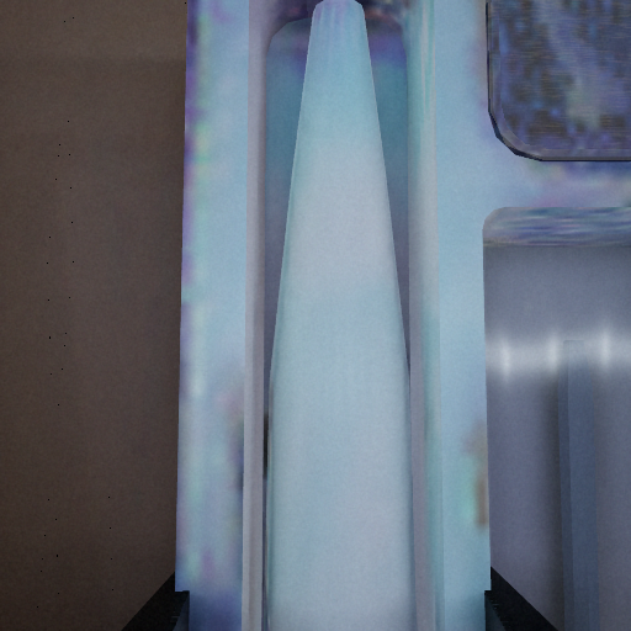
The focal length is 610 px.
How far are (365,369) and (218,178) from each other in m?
0.042

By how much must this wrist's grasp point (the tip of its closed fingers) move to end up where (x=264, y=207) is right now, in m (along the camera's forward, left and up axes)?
(0.012, 0.014, 0.070)

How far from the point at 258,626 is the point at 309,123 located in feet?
0.319

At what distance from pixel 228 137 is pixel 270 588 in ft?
0.260

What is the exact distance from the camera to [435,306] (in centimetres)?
10.7

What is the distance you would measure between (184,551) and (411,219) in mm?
78

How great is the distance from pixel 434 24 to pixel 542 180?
0.034 m

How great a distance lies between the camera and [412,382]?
5.00 inches

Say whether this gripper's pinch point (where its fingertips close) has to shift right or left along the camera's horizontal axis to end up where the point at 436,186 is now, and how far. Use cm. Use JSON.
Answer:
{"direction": "right", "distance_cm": 1.8}

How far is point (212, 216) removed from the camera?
0.346 ft

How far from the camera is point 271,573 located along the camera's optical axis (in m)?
0.106

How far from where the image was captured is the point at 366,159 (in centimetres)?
11.1

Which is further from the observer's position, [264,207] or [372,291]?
[264,207]

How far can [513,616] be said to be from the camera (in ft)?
0.304

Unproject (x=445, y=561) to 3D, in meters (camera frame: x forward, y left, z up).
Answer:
(0.100, -0.021, -0.040)

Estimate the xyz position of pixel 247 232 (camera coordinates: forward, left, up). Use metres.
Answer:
(0.106, 0.012, 0.014)

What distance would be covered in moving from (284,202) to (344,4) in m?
0.040

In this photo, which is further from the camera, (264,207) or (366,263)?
(264,207)

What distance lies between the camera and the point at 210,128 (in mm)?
107

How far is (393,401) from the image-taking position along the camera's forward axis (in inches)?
4.18

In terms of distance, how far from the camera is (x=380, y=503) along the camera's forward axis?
102 mm

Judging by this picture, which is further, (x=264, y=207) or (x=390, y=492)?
(x=264, y=207)

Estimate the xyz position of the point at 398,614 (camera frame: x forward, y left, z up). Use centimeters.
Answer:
(10.3, -1.4, -5.0)

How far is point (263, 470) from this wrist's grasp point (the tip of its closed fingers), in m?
0.023
